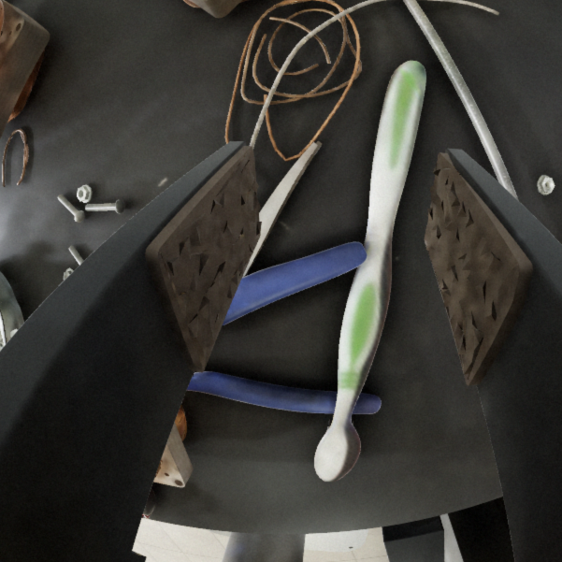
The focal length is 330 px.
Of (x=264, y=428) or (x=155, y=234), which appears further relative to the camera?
(x=264, y=428)

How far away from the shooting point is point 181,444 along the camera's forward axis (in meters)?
0.160

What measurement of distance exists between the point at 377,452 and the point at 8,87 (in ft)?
0.946

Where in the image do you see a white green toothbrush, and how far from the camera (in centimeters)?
[374, 276], 13.0 centimeters

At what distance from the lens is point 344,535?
29.09 inches

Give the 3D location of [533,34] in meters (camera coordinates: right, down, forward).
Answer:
(0.119, -0.117, 0.094)

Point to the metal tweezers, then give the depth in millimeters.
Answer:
(287, 183), 127 millimeters

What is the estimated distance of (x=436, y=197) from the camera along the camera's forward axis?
65mm

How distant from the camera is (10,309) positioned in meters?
0.170

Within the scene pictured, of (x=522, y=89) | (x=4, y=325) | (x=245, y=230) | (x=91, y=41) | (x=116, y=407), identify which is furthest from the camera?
(x=4, y=325)

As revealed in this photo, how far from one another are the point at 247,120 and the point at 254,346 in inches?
4.02

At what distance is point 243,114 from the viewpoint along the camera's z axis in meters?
0.131

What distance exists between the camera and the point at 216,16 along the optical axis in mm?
108

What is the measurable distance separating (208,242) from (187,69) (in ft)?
0.404

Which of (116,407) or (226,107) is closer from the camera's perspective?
(116,407)

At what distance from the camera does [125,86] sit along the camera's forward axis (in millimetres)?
137

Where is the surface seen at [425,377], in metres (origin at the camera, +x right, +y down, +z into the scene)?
(0.067, 0.049, 0.146)

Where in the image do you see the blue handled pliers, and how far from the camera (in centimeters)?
(299,279), 13.1 centimeters

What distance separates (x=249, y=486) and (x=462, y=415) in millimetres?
132

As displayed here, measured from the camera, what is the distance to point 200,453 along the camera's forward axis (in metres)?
0.183
